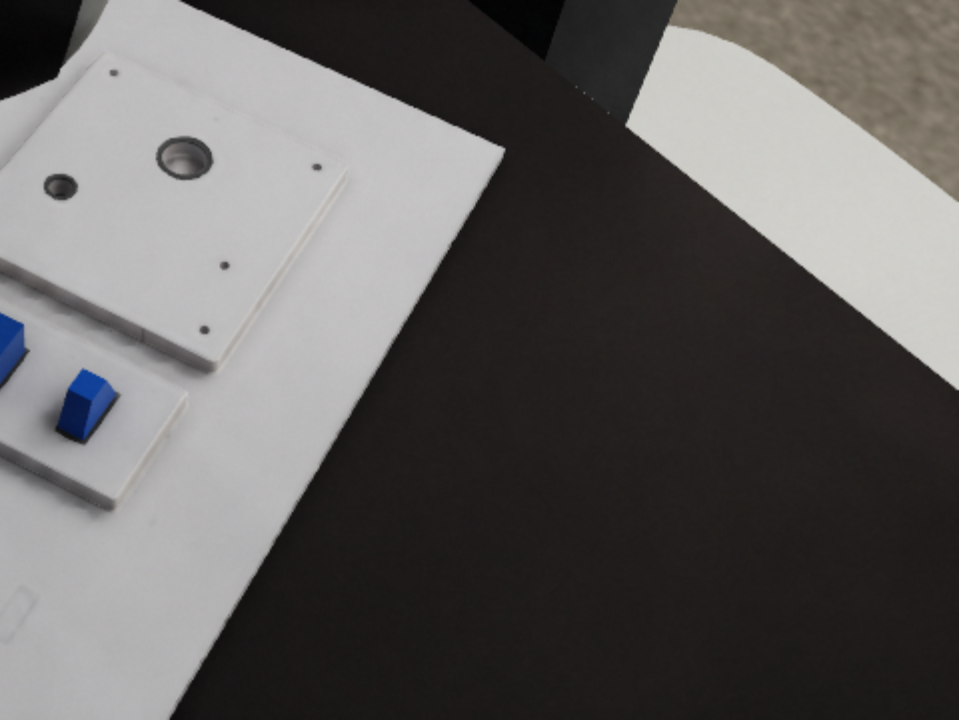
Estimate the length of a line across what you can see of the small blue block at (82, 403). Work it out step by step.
Real size ≈ 2.2 cm
Edge pixels: (64, 431), (100, 378)
Size in the image = √((100 − 64)² + (431 − 378)²) = 64 px
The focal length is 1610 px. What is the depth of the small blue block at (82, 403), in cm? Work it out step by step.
Distance = focal length × real size ÷ size in the image = 1610 × 2.2 ÷ 64 = 55.3 cm
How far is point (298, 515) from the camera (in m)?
0.55
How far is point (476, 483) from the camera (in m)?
0.57
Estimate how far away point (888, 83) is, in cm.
185.5
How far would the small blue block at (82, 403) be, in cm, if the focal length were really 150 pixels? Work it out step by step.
Distance = focal length × real size ÷ size in the image = 150 × 2.2 ÷ 64 = 5.2 cm
